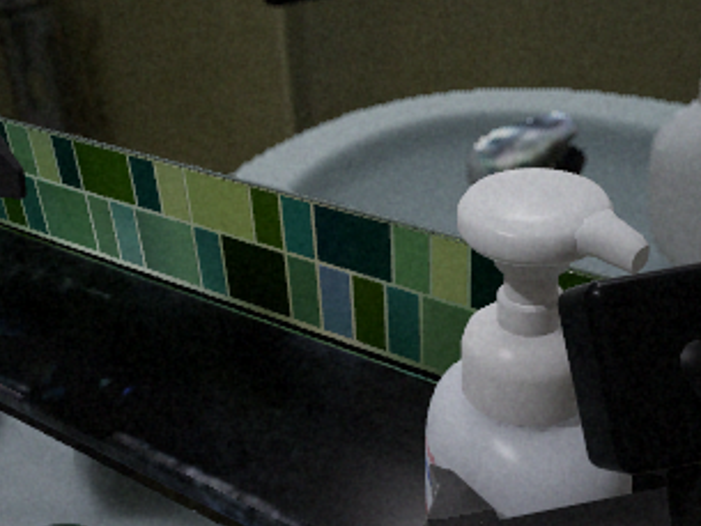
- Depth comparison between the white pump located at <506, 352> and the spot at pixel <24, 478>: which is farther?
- the spot at pixel <24, 478>
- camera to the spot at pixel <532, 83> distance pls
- ~41.1 cm
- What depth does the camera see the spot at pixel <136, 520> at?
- ~53.2 cm
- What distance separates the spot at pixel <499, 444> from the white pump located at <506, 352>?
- ~3.0 cm
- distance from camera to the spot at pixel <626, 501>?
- ~26.5 cm
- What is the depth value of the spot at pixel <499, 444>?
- ~30.8 cm
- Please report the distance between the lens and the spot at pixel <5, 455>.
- ~58.4 cm
